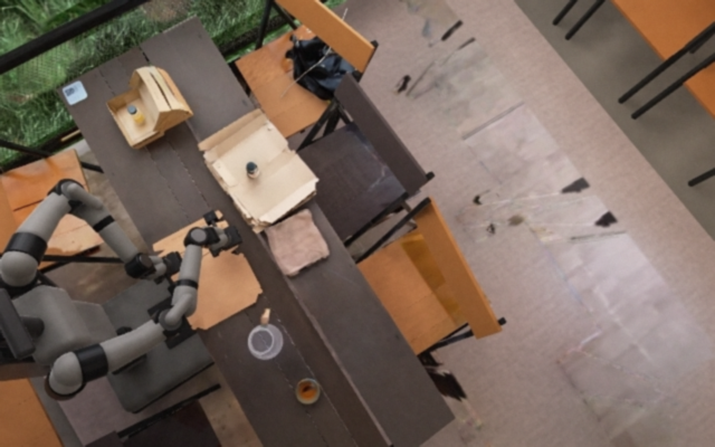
- point x=621, y=212 camera depth: 272 cm.
- spatial distance the glass jug seen at x=260, y=348 to the flattened cardboard box seen at x=207, y=144: 76 cm.
- more distant: the chair seen at x=418, y=279 or the glass jug seen at x=260, y=348: The chair.
- the flattened cardboard box seen at x=207, y=144 camera range: 198 cm.
- viewer distance to the beige folded towel seen at x=296, y=254: 192 cm.
- 3D dist the chair seen at x=418, y=279 to point x=137, y=210: 110 cm.
